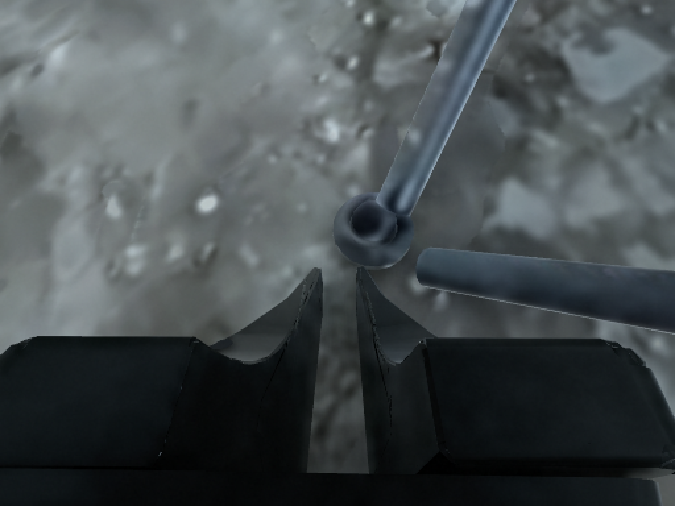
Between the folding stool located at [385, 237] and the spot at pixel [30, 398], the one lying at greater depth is the folding stool located at [385, 237].
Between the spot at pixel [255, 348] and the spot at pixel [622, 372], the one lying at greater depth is the spot at pixel [255, 348].
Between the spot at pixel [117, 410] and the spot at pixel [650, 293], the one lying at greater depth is the spot at pixel [650, 293].
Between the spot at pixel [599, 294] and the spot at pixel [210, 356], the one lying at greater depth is the spot at pixel [599, 294].
